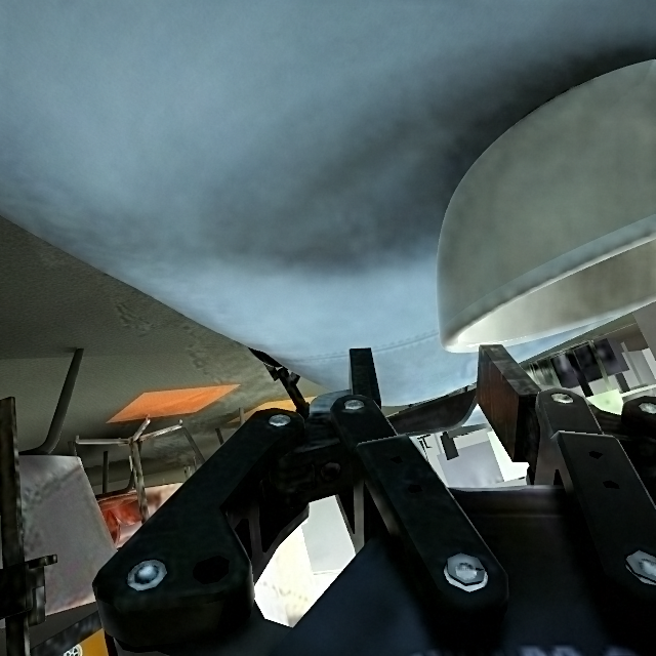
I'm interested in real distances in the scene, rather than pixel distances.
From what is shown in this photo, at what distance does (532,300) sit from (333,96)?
5.53 inches

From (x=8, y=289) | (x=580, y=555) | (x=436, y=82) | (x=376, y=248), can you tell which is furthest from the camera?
(x=8, y=289)

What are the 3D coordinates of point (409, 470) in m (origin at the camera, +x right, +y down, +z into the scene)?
(0.015, 0.026, 0.091)

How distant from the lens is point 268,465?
0.347 feet

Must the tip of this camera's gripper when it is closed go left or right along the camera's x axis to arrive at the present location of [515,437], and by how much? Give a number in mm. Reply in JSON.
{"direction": "right", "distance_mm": 18}

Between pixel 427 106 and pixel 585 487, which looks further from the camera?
pixel 427 106

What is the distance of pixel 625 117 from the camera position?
0.119m

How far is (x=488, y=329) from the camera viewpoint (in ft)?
0.692

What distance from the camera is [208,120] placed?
12.1 cm

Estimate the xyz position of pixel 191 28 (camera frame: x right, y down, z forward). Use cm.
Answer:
(-2.6, -5.7, 9.4)

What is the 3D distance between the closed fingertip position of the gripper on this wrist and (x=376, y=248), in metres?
0.077

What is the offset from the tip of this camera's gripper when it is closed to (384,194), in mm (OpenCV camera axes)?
(-12, -65, 14)

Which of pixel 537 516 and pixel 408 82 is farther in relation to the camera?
pixel 408 82

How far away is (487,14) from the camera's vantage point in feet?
0.379

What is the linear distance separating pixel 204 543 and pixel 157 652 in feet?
0.052

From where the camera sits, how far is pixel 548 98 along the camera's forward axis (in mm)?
157

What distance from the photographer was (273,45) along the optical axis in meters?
0.105

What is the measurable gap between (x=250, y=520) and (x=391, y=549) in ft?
0.104

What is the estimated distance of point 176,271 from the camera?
20.7cm

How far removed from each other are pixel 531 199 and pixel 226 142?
81 mm

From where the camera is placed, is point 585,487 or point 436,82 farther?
point 436,82

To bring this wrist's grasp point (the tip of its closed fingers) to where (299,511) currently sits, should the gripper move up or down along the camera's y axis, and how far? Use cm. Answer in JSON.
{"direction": "down", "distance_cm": 3.0}

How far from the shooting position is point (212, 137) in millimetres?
128

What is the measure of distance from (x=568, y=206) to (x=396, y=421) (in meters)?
1.388

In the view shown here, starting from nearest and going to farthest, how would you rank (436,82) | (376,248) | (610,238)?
(610,238)
(436,82)
(376,248)

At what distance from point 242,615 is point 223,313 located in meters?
0.202

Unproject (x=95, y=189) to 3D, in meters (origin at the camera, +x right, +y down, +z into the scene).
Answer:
(-0.065, -0.039, 0.138)
